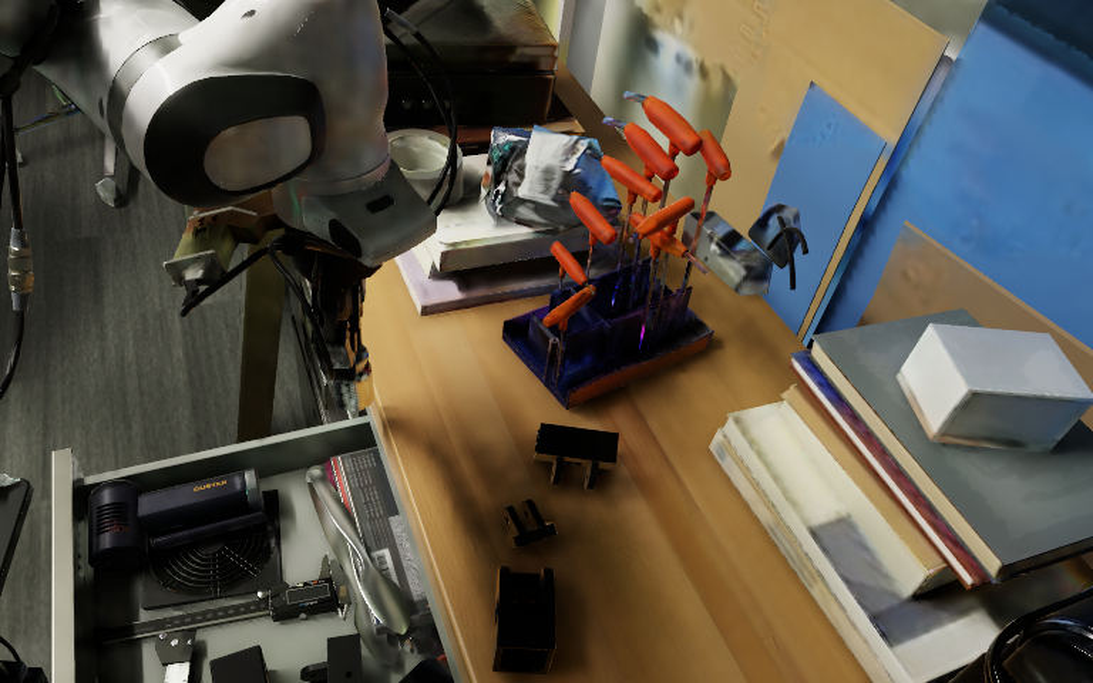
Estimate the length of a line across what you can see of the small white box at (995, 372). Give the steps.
Real size ≈ 9.6 cm
Edge pixels: (989, 448), (1000, 328)
Size in pixels = √((1000 - 989)² + (448 - 328)²) = 121 px
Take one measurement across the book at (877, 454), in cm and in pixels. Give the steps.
Real size ≈ 24.0 cm
Edge pixels: (795, 351), (980, 584)
Size in pixels = √((980 - 795)² + (584 - 351)²) = 298 px
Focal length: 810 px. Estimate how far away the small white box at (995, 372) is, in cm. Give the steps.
Distance = focal length · real size / size in pixels = 810 · 9.6 / 121 = 64.3 cm
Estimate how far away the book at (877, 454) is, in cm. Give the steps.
Distance = focal length · real size / size in pixels = 810 · 24.0 / 298 = 65.2 cm
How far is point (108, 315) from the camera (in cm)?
213.5
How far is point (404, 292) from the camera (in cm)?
94.8
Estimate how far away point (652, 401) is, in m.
0.87
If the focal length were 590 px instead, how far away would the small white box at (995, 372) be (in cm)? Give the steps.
Distance = focal length · real size / size in pixels = 590 · 9.6 / 121 = 46.8 cm
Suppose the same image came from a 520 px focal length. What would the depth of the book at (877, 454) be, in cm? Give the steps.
Distance = focal length · real size / size in pixels = 520 · 24.0 / 298 = 41.9 cm
